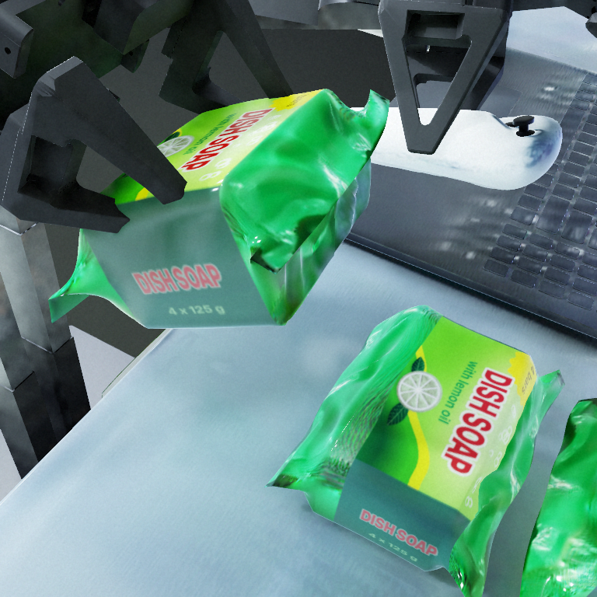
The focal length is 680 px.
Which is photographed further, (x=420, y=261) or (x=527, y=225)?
(x=527, y=225)

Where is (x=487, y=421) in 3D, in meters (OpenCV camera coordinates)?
(0.087, 0.057, 0.313)

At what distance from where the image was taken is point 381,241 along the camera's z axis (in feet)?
1.54

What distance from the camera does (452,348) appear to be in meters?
0.35

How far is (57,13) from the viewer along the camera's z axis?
0.804ft

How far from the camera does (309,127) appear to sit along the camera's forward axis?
10.62 inches

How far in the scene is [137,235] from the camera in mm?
254

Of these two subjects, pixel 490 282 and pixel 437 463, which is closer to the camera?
pixel 437 463

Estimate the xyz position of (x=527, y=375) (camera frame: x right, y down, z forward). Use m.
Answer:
(0.114, 0.038, 0.338)

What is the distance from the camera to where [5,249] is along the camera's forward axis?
102.9 cm

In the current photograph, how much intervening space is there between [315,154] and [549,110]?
43.0 cm

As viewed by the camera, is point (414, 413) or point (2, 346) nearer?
point (414, 413)

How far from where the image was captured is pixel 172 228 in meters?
0.24

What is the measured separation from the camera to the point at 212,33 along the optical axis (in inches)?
11.80

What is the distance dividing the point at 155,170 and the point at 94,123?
2.5 centimetres

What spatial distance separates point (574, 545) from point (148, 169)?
9.10 inches

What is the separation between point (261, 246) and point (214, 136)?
76 mm

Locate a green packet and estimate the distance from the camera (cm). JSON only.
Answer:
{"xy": [285, 200], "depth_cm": 24.3}
